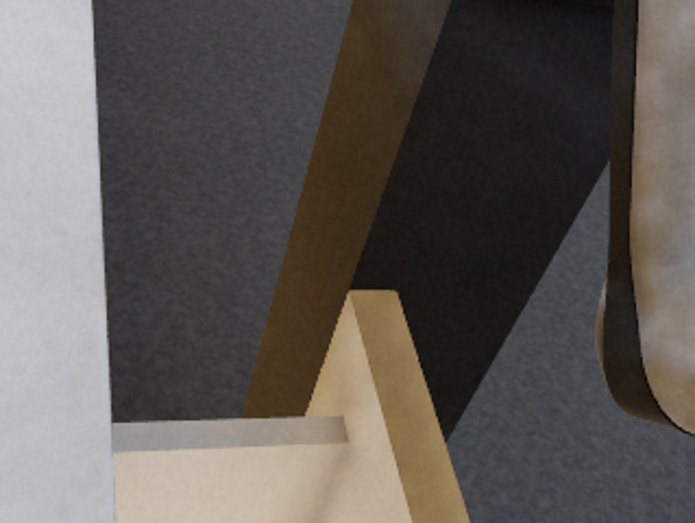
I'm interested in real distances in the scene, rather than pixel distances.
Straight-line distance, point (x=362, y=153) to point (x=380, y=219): 4.9 cm.
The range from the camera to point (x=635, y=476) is 137.2 cm.
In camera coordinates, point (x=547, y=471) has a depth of 133.7 cm.
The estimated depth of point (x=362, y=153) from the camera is 58.3 cm.
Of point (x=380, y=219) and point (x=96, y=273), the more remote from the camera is point (x=380, y=219).
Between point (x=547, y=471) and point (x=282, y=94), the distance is 94.2 cm.
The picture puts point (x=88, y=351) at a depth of 23.3 cm.
